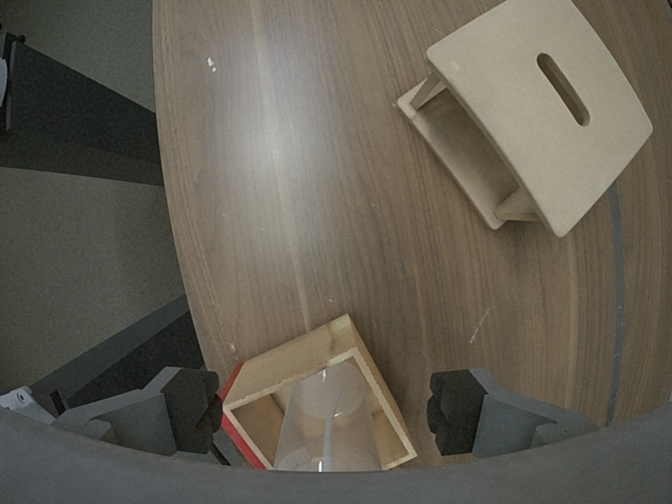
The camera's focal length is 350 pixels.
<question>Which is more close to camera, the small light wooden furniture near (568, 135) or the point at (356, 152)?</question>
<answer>small light wooden furniture near (568, 135)</answer>
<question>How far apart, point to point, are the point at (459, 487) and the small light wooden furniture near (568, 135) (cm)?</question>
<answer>23.6</answer>
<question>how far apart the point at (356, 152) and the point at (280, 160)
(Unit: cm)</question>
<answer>6.7</answer>
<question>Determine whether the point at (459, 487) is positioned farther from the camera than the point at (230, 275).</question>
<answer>No.</answer>
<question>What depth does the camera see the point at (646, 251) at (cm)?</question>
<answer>31.2</answer>
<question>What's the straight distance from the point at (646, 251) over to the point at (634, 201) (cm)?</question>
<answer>6.8</answer>
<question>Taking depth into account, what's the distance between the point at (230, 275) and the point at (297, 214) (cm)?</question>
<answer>8.4</answer>
